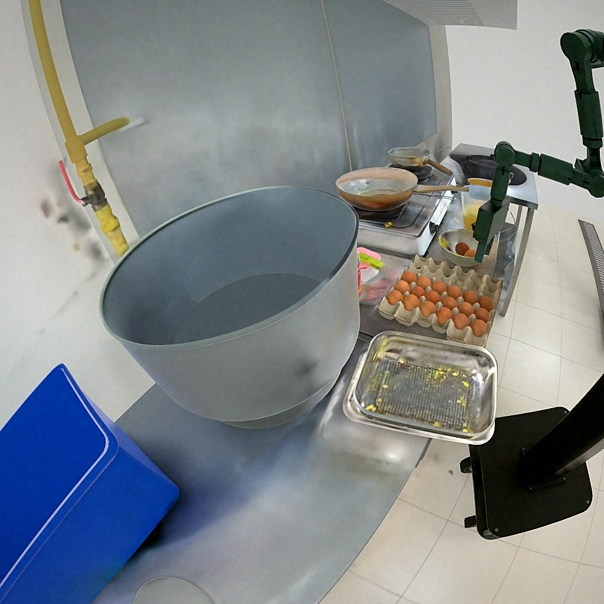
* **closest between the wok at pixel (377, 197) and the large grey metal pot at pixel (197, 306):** large grey metal pot
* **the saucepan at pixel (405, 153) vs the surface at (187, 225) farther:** saucepan at pixel (405, 153)
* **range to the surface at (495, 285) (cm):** 75.9
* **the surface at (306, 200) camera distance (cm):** 63.0
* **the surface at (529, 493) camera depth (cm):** 65.1
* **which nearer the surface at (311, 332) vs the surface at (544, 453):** surface at (311, 332)
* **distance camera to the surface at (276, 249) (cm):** 77.0
